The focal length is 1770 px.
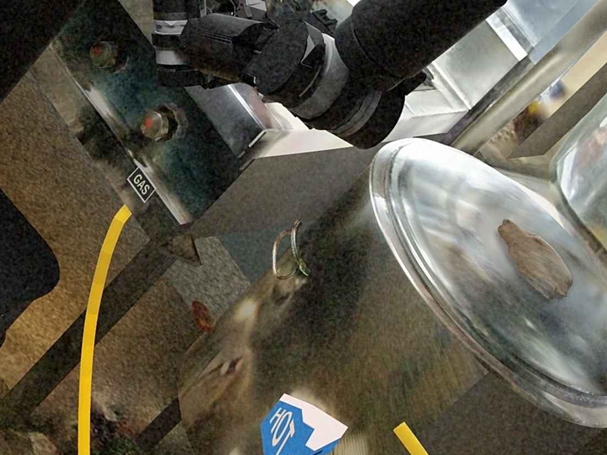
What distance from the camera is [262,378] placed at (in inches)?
106.59

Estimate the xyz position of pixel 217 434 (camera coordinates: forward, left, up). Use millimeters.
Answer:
(2758, 134, -323)

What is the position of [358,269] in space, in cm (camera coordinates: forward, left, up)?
(260.7, -8.1, -6.2)

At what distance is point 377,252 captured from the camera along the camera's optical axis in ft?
8.482

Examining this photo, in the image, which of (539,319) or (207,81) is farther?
(539,319)

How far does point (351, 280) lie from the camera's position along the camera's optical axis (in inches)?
102.88

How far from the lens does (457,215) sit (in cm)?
269.4

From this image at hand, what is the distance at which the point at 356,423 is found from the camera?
2621 millimetres

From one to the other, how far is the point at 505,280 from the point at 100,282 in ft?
2.027

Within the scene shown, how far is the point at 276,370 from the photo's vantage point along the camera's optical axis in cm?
269.0

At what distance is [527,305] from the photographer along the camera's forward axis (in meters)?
2.639

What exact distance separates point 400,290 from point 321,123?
1.810 ft

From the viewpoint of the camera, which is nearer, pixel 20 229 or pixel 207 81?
pixel 207 81

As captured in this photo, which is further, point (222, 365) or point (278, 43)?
point (222, 365)

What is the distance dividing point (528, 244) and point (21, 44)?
0.901 m

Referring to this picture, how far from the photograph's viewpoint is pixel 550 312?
8.768ft

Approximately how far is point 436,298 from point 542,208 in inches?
18.87

